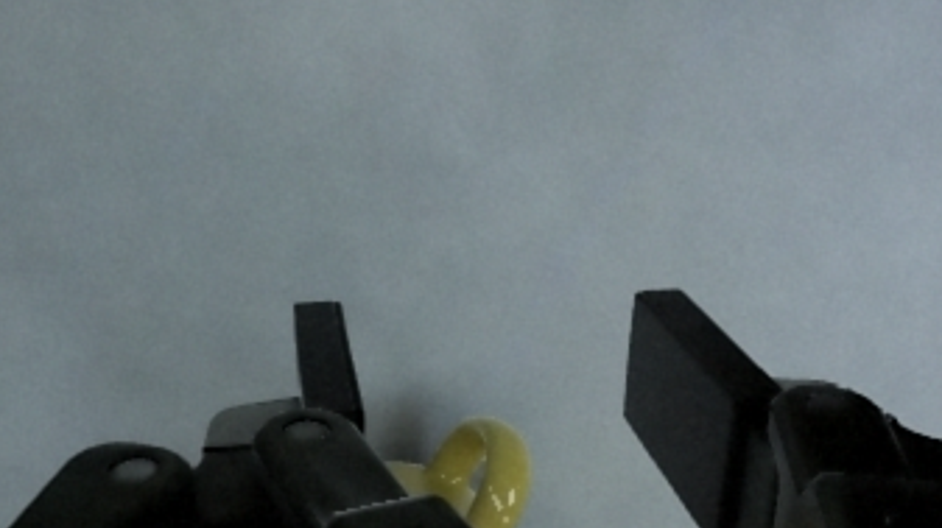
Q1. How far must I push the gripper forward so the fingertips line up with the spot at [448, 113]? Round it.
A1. ~23 cm

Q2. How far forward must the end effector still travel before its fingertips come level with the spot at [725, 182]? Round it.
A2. ~23 cm

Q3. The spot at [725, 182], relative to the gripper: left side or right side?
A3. right

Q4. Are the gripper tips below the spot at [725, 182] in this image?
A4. yes

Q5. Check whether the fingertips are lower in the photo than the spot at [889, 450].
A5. no

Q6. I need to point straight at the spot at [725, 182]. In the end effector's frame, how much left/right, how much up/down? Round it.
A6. right by 13 cm / down by 4 cm

